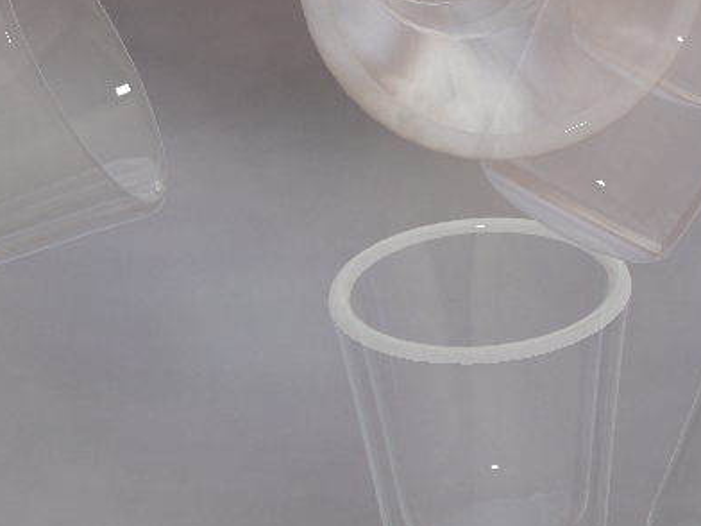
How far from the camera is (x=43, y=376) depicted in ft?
0.621

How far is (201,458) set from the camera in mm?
194

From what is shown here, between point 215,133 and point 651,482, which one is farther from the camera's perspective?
point 651,482

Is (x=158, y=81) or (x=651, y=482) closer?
(x=158, y=81)

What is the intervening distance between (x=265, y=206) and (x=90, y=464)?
0.041m

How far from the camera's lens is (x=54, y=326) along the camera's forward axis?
187 millimetres

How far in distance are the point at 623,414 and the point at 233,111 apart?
0.064 meters

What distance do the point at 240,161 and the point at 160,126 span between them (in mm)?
10

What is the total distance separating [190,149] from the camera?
0.589 ft

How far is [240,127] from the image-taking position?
179 mm

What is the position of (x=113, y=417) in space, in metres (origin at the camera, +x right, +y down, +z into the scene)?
(-0.029, 0.019, 0.192)

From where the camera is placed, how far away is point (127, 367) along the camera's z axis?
0.189m

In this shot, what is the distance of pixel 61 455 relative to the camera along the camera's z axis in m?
0.193

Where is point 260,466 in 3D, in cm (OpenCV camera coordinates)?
(-1.1, 2.6, 19.5)

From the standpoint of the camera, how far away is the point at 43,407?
0.191m
